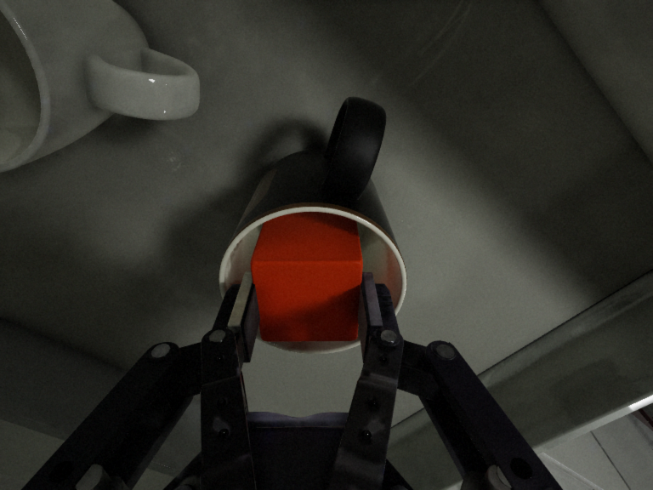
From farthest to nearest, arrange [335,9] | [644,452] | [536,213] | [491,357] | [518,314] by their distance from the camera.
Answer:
[644,452] → [491,357] → [518,314] → [536,213] → [335,9]

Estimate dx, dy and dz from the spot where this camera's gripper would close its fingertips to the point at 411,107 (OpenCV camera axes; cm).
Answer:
(6.0, -10.3, 3.7)

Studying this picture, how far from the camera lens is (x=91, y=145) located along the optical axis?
0.216 metres

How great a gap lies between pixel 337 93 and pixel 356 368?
0.820 feet

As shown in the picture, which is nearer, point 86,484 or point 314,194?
point 86,484

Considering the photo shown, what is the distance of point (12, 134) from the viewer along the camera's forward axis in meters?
0.144

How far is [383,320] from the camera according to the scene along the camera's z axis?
136mm

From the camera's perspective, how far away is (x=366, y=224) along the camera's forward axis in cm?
14.4

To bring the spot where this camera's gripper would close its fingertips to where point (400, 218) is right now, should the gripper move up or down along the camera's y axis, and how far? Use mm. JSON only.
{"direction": "up", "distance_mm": 39}

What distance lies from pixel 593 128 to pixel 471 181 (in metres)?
0.077

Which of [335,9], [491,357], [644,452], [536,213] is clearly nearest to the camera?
[335,9]

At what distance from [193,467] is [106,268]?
9.15 inches

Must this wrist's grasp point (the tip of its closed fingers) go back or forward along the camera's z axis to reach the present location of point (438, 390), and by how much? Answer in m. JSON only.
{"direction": "back", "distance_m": 0.049}

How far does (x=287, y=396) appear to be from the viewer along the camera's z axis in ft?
1.166

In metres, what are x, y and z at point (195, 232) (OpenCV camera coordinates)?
(-0.096, -0.009, 0.250)

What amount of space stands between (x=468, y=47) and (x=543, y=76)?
5.0 centimetres

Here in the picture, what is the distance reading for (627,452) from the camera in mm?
871

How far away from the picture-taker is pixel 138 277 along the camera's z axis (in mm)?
272

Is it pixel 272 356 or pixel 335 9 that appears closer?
pixel 335 9

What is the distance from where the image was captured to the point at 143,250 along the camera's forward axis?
0.258 metres

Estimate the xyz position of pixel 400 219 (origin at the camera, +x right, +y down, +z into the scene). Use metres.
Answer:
(0.054, -0.018, 0.245)

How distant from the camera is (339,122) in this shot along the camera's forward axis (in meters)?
0.179

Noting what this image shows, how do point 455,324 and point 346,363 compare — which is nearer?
point 455,324

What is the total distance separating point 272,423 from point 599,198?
0.263m

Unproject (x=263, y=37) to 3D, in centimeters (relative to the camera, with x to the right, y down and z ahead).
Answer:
(-3.5, -11.4, 18.5)

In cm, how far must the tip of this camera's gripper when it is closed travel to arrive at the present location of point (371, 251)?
7.0

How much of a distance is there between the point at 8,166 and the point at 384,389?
146 millimetres
